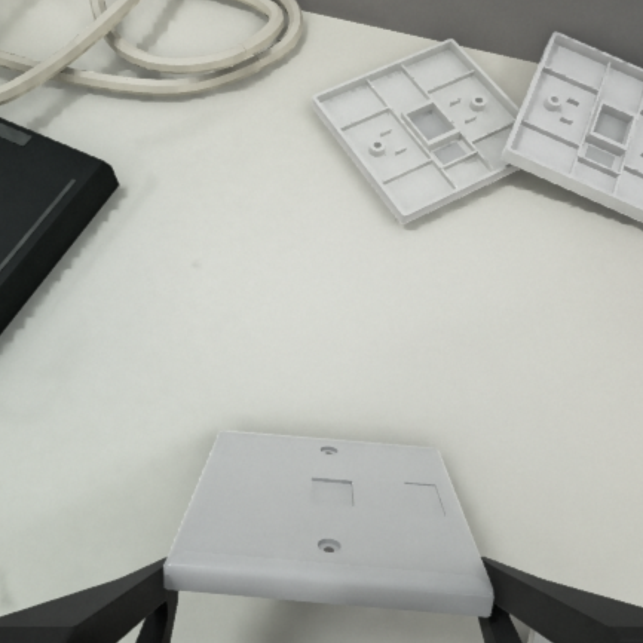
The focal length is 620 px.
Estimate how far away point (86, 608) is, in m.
0.123
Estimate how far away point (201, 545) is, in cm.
17.1
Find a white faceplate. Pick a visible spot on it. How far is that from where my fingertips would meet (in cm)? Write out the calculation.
Where the fingertips would meet: pixel (325, 576), depth ~ 18.6 cm
White faceplate: pixel (406, 545), depth ~ 17.8 cm
Forward = object depth - fingertip depth = 17.8 - 18.6 = -0.8 cm
Right of the fingertips ~ 2.3 cm
Down from the fingertips ~ -1.2 cm
Straight-line distance = sqrt(forward**2 + right**2 + down**2) = sqrt((-0.8)**2 + 2.3**2 + (-1.2)**2) = 2.7 cm
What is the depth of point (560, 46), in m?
0.327
